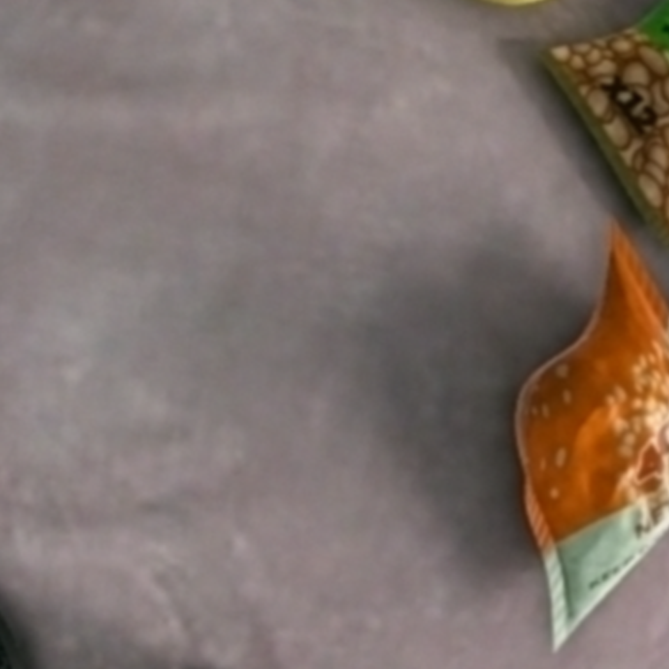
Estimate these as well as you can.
[INFO] camera proximity point <12, 293> vs point <470, 267>: point <12, 293>
[INFO] range point <470, 267> to point <12, 293>: 6.6 inches
[INFO] Euclidean distance point <398, 488> to point <385, 118>: 5.5 inches
[INFO] sensor-to-point <385, 118> distance: 8.8 inches
